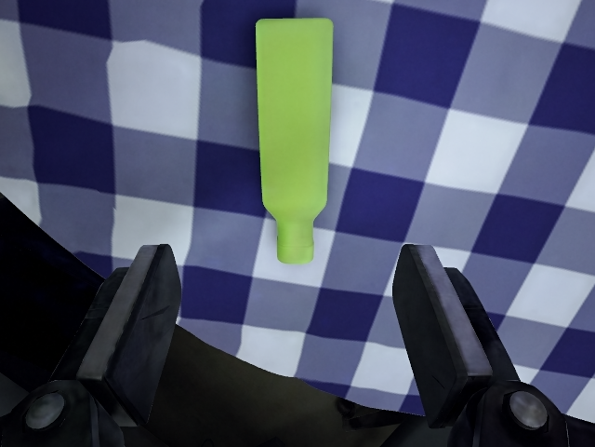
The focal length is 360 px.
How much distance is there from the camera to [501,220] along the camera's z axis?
220mm

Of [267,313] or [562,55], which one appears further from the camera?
[267,313]

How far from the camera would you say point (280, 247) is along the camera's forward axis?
0.20 meters

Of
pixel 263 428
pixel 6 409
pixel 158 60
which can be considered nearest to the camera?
pixel 158 60

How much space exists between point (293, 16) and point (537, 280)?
21.8 cm

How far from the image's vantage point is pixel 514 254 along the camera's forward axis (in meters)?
0.23

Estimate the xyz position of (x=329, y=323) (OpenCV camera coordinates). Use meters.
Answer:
(0.022, 0.069, 0.250)

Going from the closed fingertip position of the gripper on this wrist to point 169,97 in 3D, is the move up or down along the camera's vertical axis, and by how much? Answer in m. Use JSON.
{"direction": "up", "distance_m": 0.075}

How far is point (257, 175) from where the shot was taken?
206 millimetres

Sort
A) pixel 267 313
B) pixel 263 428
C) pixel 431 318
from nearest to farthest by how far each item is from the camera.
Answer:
pixel 431 318 < pixel 267 313 < pixel 263 428

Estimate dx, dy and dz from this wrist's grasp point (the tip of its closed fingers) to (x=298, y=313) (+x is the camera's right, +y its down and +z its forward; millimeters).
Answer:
(4, 52, 143)

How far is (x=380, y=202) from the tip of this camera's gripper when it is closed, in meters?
0.12

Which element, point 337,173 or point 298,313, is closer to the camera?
point 337,173

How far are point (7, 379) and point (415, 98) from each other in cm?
142.9

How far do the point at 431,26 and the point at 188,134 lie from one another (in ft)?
0.44

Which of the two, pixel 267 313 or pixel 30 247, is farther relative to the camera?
pixel 30 247

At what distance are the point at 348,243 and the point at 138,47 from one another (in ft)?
0.51

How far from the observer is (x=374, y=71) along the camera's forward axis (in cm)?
18.4

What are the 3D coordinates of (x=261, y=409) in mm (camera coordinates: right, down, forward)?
(-132, 681, 1331)

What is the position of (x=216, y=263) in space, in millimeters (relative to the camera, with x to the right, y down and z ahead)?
(-52, 25, 229)

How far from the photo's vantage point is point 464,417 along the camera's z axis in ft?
0.21

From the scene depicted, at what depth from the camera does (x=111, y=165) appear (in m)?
0.20

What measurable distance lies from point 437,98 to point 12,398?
4.682 feet

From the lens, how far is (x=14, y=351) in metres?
0.69

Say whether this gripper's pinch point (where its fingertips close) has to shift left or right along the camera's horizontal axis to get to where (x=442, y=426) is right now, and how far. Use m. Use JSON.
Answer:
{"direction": "right", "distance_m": 0.033}

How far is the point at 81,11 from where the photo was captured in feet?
0.56

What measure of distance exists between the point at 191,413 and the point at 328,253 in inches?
53.74
